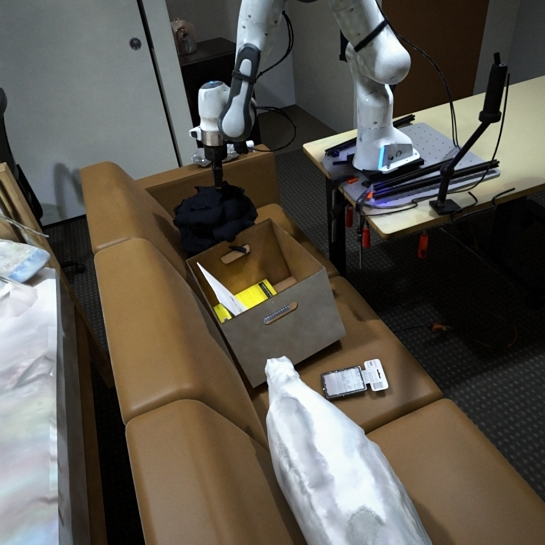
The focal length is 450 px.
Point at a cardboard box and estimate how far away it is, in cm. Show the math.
Location: (306, 285)
Endpoints: (218, 324), (325, 267)
Size in the image = √((325 − 218)² + (324 − 267)²) = 121 px
Physical size ≈ 31.6 cm
Distance from the camera = focal length × physical size / size in the image = 450 × 31.6 / 121 = 117.5 cm
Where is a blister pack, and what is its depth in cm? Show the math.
Location: (338, 379)
Endpoints: (323, 386), (384, 373)
Size in the image = √((384 − 323)² + (386 − 373)²) = 62 px
Physical size ≈ 17.5 cm
Distance from the camera = focal length × physical size / size in the image = 450 × 17.5 / 62 = 127.0 cm
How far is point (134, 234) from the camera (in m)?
1.291
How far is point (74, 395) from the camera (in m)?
1.259
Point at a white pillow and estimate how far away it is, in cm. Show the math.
Location: (333, 477)
Endpoints: (279, 486), (371, 441)
Size in the image = √((371 − 279)² + (486 − 441)²) = 102 px
Physical size ≈ 18.5 cm
Distance from the camera = focal length × physical size / size in the image = 450 × 18.5 / 102 = 81.6 cm
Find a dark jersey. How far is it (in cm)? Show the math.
Location: (200, 215)
Endpoints: (176, 226), (251, 201)
Size in the image = √((251 − 176)² + (226 − 201)²) = 79 px
Physical size ≈ 27.2 cm
Distance from the camera = focal length × physical size / size in the image = 450 × 27.2 / 79 = 154.9 cm
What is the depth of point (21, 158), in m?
2.732
